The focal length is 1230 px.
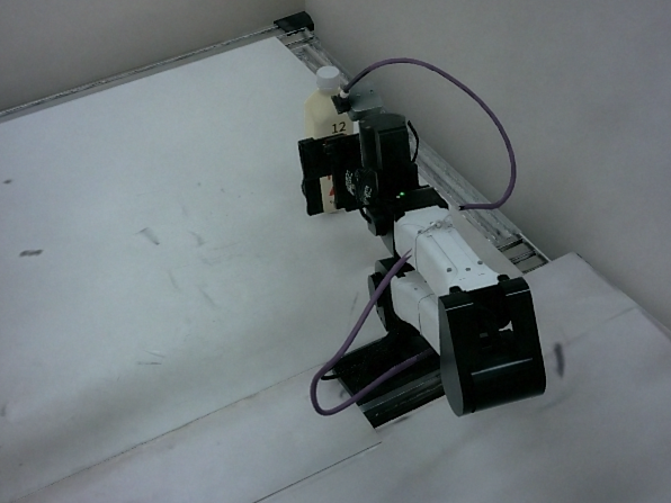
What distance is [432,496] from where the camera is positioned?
1.39 metres

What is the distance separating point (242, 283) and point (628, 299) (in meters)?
0.52

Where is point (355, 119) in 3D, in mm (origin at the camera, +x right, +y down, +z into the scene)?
(24, -164, 1531)

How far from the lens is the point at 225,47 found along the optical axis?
212.8 centimetres

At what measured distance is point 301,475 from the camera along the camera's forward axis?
1.41 m

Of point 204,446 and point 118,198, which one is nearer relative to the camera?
point 204,446

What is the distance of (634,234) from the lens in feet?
5.19

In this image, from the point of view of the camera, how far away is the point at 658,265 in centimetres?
156.5

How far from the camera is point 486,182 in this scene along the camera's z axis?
1.82m

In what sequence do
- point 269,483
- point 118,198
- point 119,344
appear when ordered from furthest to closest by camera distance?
point 118,198
point 119,344
point 269,483

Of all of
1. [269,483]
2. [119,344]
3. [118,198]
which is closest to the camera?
[269,483]

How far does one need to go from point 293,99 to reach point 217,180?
0.23 metres

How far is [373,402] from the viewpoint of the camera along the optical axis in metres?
1.50

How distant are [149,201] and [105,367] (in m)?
0.33

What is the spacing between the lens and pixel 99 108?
1.97 m

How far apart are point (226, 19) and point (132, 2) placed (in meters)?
0.19

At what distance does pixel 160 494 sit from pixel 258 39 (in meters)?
0.99

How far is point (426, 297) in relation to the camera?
1.38 metres

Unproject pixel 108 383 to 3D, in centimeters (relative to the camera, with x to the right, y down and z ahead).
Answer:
(-28.1, 16.3, 153.2)

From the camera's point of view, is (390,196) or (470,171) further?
(470,171)

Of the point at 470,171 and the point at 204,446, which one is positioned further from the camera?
the point at 470,171

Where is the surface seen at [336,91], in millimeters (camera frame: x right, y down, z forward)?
(1, -214, 1653)

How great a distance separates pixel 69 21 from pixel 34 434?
780mm
